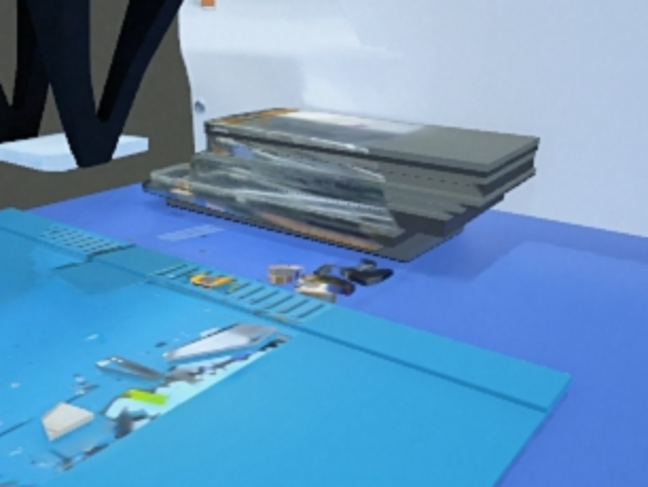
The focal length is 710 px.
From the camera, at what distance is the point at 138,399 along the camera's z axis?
0.191 metres

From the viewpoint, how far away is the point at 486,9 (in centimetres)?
34.1

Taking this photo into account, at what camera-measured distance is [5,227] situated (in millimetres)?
325

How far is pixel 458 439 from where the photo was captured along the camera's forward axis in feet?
0.607

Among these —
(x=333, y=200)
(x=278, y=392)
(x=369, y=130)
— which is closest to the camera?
(x=278, y=392)

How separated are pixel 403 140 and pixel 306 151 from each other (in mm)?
44

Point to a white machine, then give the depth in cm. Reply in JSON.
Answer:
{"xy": [621, 28], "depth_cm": 31.4}

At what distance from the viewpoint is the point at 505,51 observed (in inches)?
13.44

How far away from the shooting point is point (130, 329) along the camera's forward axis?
0.763ft

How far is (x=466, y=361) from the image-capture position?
222mm

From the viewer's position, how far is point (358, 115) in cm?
39.0

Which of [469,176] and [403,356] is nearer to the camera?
[403,356]

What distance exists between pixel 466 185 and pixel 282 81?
0.160 metres

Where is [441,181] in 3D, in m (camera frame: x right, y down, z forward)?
(0.046, -0.025, 0.298)

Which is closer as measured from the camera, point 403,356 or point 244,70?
point 403,356

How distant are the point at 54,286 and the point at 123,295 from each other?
29mm

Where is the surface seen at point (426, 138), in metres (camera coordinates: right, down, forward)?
(0.045, -0.047, 0.328)

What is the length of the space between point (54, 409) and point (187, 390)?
0.037 metres
